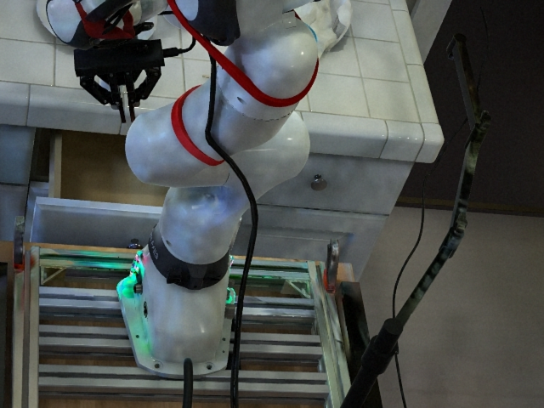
Prompt: Tell me the distance from the camera to the spot at x=101, y=105. Give it in feet. Roughly is fine.
Response: roughly 7 ft

Prompt: Could you estimate how far the spot at x=271, y=299 is from the camera in feet? Roughly is fine.
Response: roughly 6 ft

Prompt: is the spot at x=155, y=203 behind the spot at x=242, y=351 depth-wise
Response: yes

